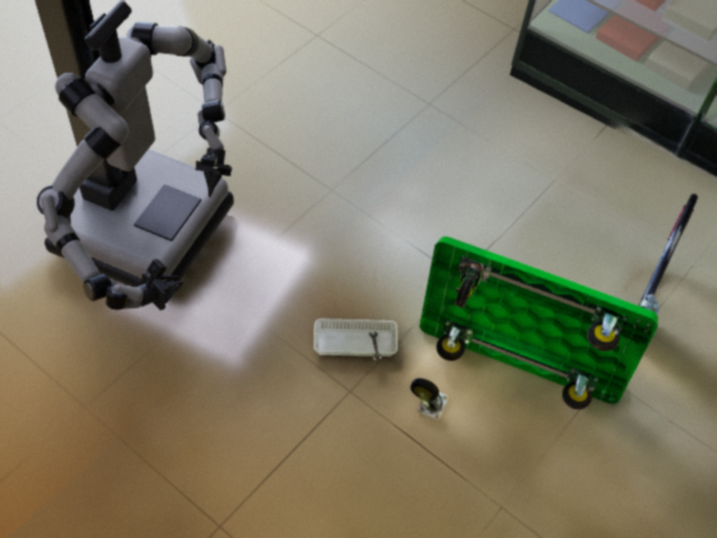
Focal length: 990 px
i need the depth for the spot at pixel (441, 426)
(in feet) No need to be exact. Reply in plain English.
From the viewpoint of this photo, the spot at pixel (441, 426) is 10 feet away.

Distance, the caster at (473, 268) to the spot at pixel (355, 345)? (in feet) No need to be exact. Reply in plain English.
distance from the caster at (473, 268) to the spot at pixel (355, 345) is roughly 2 feet

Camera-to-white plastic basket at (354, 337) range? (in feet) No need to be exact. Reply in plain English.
From the lens, the white plastic basket at (354, 337) is about 11 feet away.

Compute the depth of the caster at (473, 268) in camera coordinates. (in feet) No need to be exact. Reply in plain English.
The caster at (473, 268) is at a depth of 10 feet.

